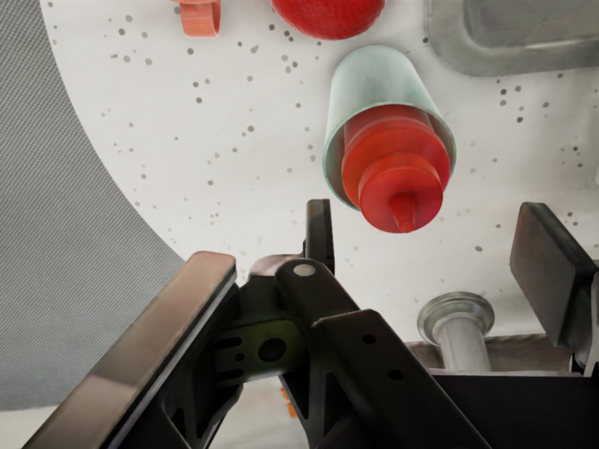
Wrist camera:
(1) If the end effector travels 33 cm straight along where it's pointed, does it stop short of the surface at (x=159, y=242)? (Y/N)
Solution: N
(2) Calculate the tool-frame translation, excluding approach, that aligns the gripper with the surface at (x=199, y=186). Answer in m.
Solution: left: 0.088 m, down: 0.042 m
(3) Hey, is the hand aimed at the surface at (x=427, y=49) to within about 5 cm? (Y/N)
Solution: Y
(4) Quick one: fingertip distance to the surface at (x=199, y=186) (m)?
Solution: 0.159 m
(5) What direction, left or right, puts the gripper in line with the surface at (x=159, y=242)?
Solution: left
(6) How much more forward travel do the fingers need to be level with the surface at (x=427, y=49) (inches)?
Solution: 4.5 in
